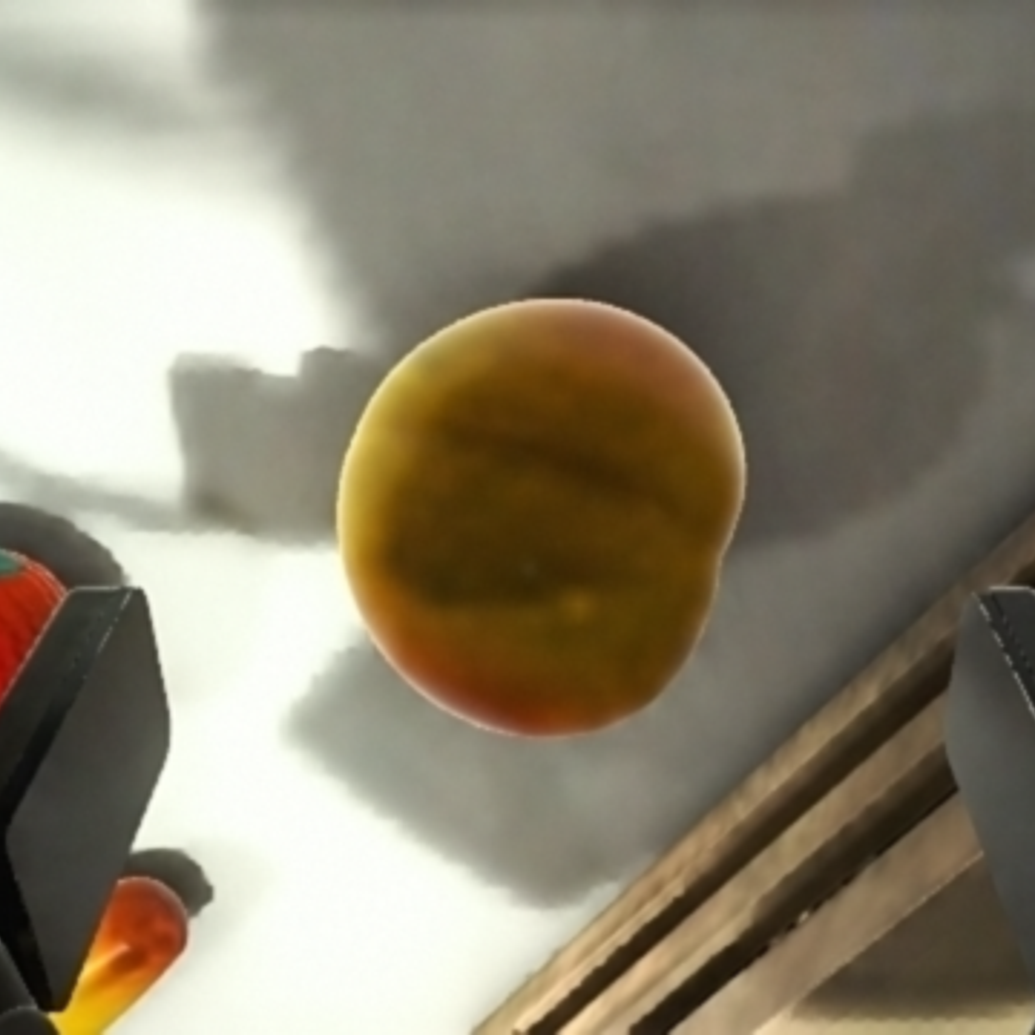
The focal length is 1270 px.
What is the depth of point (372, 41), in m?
0.179
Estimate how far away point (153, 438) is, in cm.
21.0
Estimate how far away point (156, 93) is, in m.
0.183
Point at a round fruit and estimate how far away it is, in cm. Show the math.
Pixel: (544, 435)
Edges: (471, 722), (597, 301)
Span in the image = √((597 - 471)² + (722 - 301)²) = 439 px
Actual span ≈ 5.8 cm
Depth = focal length · actual span / span in the image = 1270 · 5.8 / 439 = 16.8 cm
